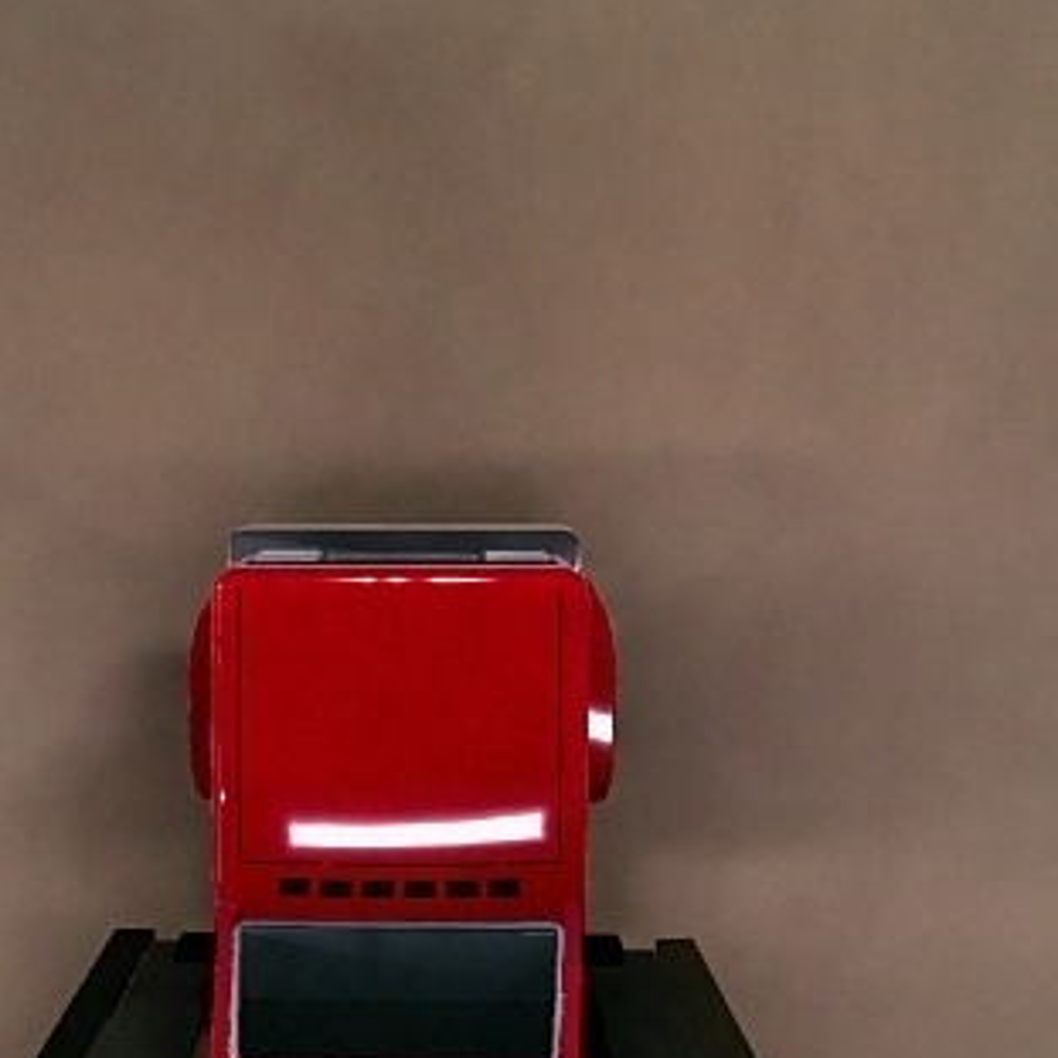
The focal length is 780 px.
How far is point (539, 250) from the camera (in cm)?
10.8
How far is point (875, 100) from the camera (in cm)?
10.6
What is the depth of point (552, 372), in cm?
11.1
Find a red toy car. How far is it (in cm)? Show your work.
Location: (348, 896)
Opposite edges: (214, 906), (585, 906)
Size in the image = 585 - 214 = 371 px
Actual size ≈ 3.8 cm
Distance from the camera = focal length · actual size / size in the image = 780 · 3.8 / 371 = 8.0 cm
